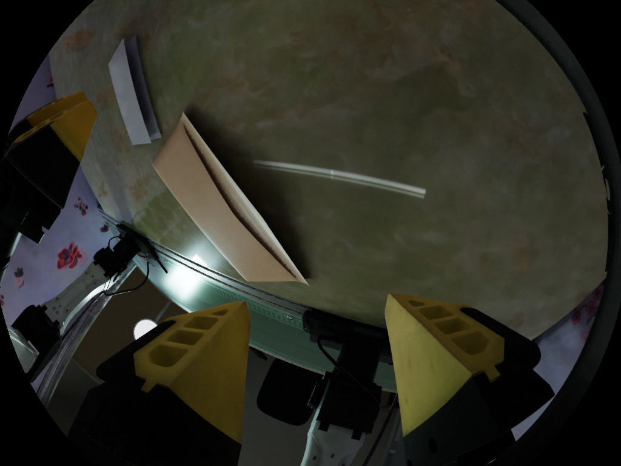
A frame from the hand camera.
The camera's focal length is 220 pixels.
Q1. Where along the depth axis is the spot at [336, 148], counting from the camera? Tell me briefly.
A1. The spot at [336, 148] sits about 13.5 cm away.

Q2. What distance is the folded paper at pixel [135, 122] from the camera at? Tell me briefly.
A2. Estimated at 16.7 cm.

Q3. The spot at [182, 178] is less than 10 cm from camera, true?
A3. no

